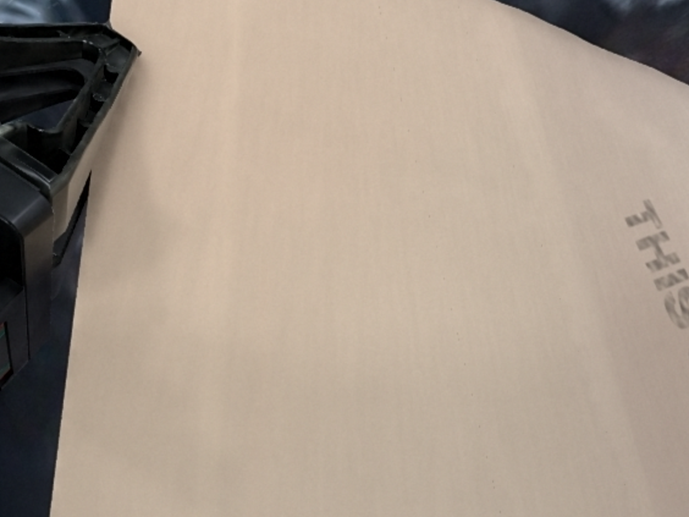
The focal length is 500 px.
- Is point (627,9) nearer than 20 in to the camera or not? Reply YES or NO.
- YES
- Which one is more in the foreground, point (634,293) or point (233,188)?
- point (233,188)
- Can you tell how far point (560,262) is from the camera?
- ~8.2 in
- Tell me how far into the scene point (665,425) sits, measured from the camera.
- ~7.4 in
